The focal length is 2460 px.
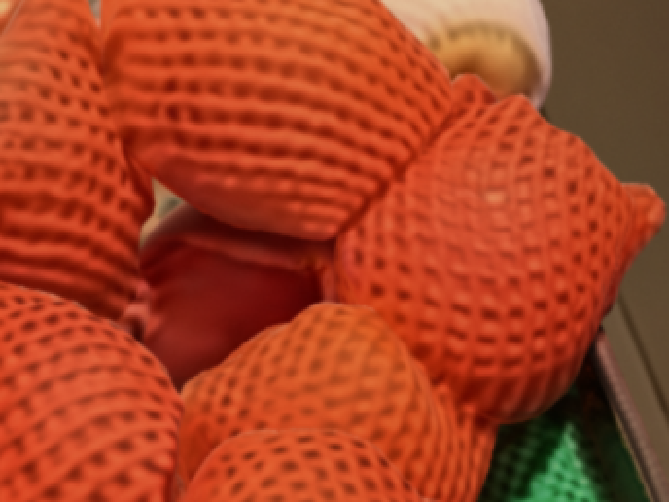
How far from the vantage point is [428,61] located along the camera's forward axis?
2.599 feet

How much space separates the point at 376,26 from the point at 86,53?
92 mm

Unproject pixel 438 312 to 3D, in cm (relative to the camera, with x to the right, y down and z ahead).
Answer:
(3.2, 1.9, 75.9)

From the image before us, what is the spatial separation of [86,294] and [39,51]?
0.078 metres

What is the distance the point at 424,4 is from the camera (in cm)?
83.5

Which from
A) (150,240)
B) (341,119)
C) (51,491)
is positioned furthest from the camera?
(150,240)

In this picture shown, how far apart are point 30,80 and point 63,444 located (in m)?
0.133

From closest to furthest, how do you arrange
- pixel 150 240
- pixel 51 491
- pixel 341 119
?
pixel 51 491, pixel 341 119, pixel 150 240

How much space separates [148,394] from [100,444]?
2.4cm

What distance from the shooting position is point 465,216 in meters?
0.765

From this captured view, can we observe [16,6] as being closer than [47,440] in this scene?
No

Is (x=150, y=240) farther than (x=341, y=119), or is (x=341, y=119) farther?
(x=150, y=240)

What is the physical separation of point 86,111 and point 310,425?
12.4 centimetres

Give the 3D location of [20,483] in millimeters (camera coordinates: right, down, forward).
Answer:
(-87, 64, 679)

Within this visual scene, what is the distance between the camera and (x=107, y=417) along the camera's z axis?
686 mm

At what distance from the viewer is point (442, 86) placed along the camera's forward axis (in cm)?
79.1

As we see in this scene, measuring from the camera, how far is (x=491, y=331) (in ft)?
2.494

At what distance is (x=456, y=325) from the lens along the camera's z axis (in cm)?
76.0

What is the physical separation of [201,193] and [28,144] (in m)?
0.056

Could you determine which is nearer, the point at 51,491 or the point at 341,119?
the point at 51,491

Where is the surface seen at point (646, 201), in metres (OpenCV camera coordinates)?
(0.103, -0.016, 0.813)

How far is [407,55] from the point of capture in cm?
78.1

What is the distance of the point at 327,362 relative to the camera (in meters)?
0.744
